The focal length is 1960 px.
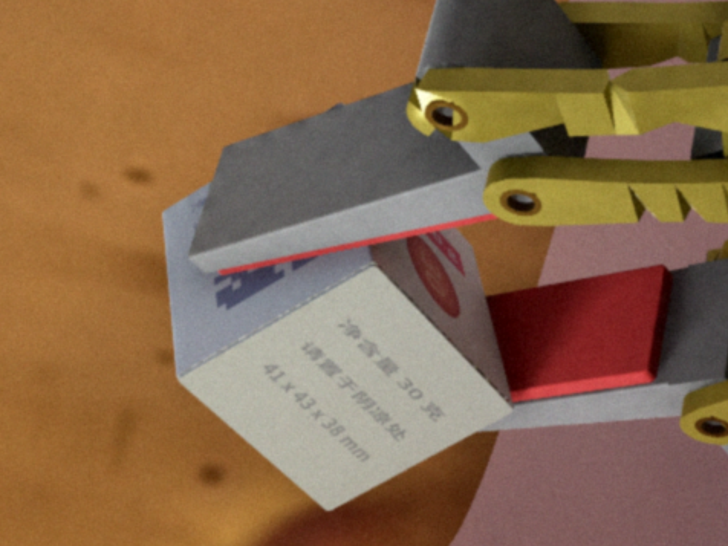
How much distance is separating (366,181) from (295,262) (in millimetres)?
22

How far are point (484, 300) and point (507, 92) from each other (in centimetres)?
9.2

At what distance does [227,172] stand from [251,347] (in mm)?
32

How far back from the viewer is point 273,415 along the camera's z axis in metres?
0.317

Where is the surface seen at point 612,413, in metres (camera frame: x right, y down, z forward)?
(0.041, 0.023, 0.324)

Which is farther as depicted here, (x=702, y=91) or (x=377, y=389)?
(x=377, y=389)

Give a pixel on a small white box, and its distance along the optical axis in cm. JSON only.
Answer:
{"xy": [300, 361], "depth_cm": 30.9}

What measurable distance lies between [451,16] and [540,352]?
0.082 meters

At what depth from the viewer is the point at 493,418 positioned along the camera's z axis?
1.063ft

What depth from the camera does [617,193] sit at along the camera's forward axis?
26.6 cm

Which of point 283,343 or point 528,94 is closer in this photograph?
point 528,94

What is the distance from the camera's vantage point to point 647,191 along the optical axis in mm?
264

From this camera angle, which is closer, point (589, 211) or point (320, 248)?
point (589, 211)

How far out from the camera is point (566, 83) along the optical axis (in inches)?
9.92

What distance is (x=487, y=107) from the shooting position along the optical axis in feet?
0.847

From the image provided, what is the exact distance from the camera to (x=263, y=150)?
31.7cm

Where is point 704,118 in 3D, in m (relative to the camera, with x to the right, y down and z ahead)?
(0.044, -0.020, 0.251)

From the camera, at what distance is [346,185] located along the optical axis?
296 mm
